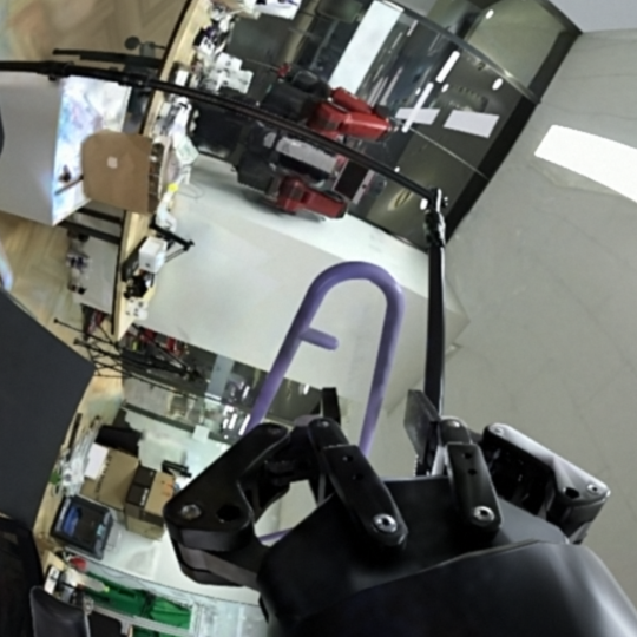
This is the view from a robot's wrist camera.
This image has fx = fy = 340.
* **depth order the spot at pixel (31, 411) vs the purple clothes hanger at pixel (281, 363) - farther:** the spot at pixel (31, 411)
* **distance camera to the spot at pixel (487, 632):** 2.2 cm
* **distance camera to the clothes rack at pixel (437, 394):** 31.8 cm
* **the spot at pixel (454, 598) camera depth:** 2.9 cm
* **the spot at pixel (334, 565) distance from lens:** 5.9 cm
